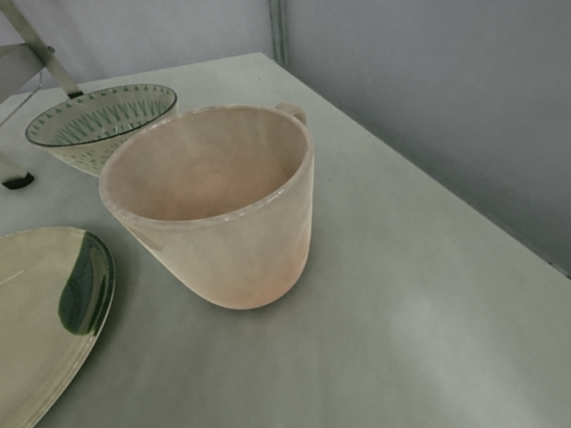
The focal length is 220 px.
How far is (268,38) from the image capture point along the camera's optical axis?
555 millimetres

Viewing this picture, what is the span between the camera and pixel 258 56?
50.9 centimetres

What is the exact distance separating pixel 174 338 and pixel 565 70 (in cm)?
32.0

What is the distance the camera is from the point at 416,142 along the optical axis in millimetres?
292

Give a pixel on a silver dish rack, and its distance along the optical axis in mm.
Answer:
[5,64], 293 mm

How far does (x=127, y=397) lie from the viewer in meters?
0.110

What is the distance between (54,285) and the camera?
15.1cm

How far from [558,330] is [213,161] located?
22.1 centimetres

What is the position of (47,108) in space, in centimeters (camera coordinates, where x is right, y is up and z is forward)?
(-39.4, 17.5, 38.0)

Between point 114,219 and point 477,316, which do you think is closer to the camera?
point 477,316

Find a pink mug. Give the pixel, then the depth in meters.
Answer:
(218, 167), 0.147 meters

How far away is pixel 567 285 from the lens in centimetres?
12.9

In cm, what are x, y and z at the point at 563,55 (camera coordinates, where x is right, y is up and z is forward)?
(19.8, 11.3, 15.3)

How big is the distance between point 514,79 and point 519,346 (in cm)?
20.8

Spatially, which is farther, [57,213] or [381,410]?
[57,213]

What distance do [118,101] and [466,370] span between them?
358mm

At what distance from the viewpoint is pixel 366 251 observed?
155 mm

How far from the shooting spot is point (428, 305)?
0.419ft

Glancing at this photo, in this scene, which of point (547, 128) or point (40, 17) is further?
point (40, 17)
